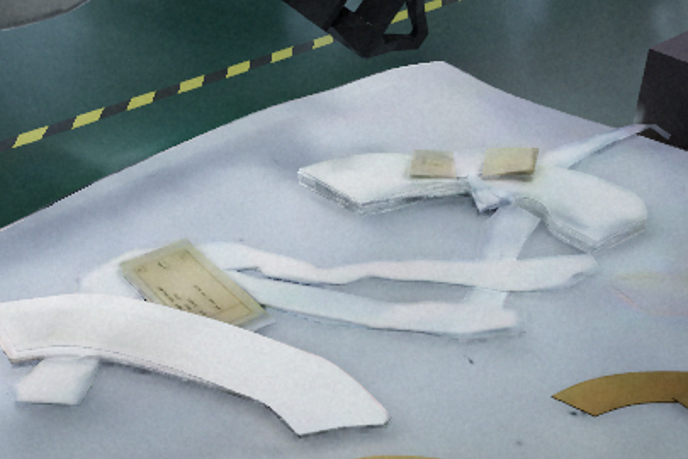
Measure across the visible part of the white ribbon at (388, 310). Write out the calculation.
True size ≈ 18.3 cm
Edges: (244, 292), (526, 328)
Apparent size = √((526 − 244)² + (328 − 292)²) = 284 px
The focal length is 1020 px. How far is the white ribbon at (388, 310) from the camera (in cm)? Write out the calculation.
Distance = focal length × true size ÷ apparent size = 1020 × 18.3 ÷ 284 = 65.7 cm
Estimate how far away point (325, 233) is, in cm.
72.7
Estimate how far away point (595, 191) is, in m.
0.764
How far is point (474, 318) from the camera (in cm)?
65.1
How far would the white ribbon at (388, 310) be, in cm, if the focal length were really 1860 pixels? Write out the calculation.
Distance = focal length × true size ÷ apparent size = 1860 × 18.3 ÷ 284 = 119.9 cm
